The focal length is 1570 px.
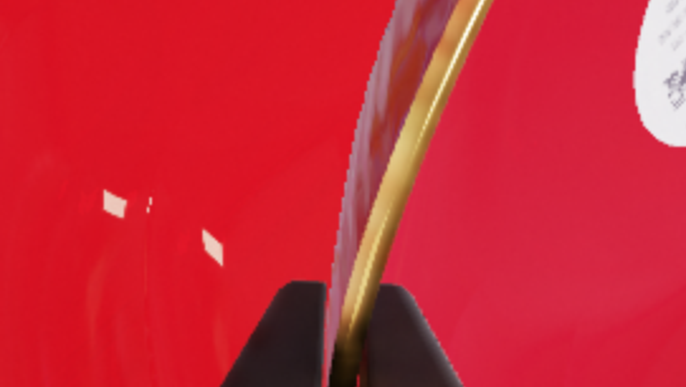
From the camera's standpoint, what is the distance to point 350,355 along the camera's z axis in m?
0.097

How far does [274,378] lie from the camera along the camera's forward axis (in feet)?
0.319

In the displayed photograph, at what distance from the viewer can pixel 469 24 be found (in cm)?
8.8

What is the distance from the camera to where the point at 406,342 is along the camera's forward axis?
4.07 inches

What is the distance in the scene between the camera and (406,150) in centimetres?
9.0

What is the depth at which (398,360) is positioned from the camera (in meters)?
0.101

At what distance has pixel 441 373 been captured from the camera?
99 mm
